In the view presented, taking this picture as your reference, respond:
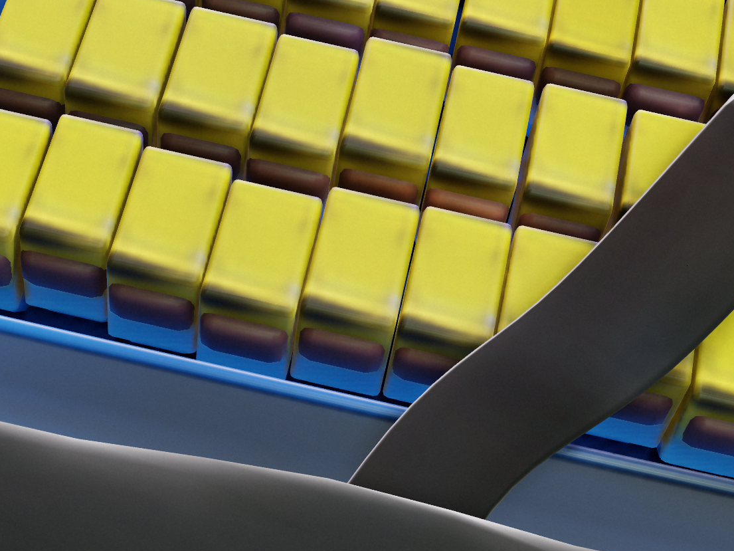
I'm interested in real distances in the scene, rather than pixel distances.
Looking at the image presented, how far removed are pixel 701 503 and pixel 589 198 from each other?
68 millimetres

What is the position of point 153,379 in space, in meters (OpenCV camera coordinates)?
(-0.038, 0.019, 0.330)

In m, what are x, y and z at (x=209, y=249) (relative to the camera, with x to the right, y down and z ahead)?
(-0.030, -0.005, 0.347)

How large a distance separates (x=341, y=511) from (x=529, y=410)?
0.175 ft

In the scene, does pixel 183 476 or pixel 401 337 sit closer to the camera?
pixel 183 476

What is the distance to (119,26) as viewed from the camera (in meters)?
0.372

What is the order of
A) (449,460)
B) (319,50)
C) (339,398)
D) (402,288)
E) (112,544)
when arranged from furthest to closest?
(319,50)
(402,288)
(339,398)
(449,460)
(112,544)

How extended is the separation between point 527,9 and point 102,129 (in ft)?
0.307

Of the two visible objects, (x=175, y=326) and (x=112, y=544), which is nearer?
(x=112, y=544)

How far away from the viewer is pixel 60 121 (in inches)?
14.11

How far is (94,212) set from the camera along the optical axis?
34.8 centimetres

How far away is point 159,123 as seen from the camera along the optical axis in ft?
1.198

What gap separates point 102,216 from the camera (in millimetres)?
347

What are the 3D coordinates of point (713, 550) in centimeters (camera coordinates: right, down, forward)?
(6.5, 5.1, 34.4)

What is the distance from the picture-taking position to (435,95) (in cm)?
37.2

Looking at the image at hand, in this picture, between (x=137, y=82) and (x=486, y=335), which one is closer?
(x=486, y=335)

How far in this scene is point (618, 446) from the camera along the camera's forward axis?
37.6 centimetres

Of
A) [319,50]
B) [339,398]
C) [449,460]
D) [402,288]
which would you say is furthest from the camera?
[319,50]

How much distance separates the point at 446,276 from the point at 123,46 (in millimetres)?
81

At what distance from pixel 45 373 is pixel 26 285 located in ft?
0.089

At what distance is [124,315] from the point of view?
1.152 ft

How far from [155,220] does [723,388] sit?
0.111 meters

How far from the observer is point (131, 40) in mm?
371
